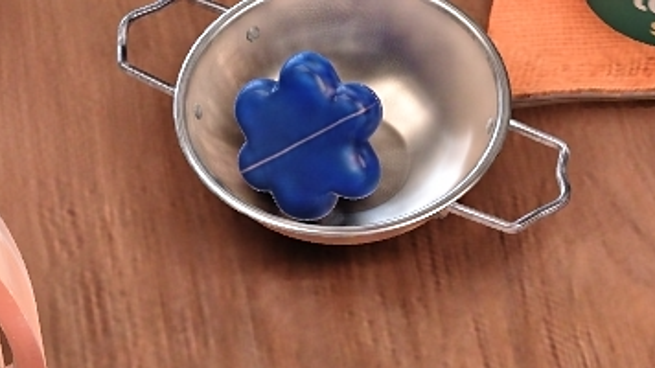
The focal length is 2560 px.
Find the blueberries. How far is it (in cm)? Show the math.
Pixel: (291, 131)
Edge pixels: (308, 51), (308, 220)
Span in pixels = 220 − 51 = 169 px
Real span ≈ 4.9 cm
Depth = focal length × real span / span in pixels = 2560 × 4.9 / 169 = 74.2 cm
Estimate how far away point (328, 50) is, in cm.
78.2
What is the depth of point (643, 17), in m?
0.773
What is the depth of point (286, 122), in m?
0.738
